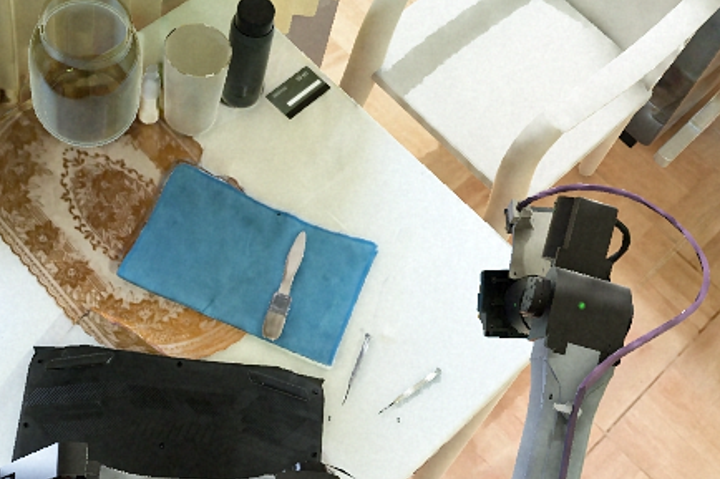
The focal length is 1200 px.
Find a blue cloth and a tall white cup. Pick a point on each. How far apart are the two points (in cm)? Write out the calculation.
Blue cloth: at (213, 231), depth ~ 158.9 cm
Tall white cup: at (184, 77), depth ~ 153.7 cm
Difference in the image plane ~ 20.1 cm
Depth difference = 158.9 - 153.7 = 5.2 cm
Distance = sqrt(difference in the image plane**2 + depth difference**2) = sqrt(20.1**2 + 5.2**2) = 20.8 cm
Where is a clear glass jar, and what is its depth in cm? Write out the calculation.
Position in the image: (98, 85)
Edges: (28, 65), (142, 65)
Apparent span = 142 - 28 = 114 px
Real span ~ 14.2 cm
Depth = focal length * real span / apparent span = 1200 * 14.2 / 114 = 149.5 cm
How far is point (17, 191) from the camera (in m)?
1.576
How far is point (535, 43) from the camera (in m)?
2.197
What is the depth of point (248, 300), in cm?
154.8
